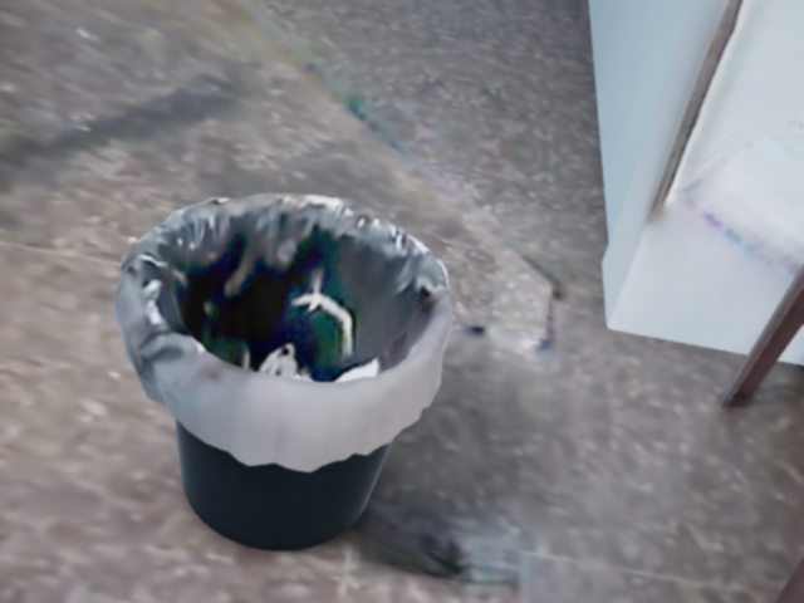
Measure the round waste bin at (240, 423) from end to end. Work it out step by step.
Physical size ≈ 28.9 cm
Edges: (240, 198), (365, 504)
Size in pixels = sqrt((365 - 240)^2 + (504 - 198)^2) = 331 px
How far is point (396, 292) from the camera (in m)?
1.00
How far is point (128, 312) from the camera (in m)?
0.88
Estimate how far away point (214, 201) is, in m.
0.98
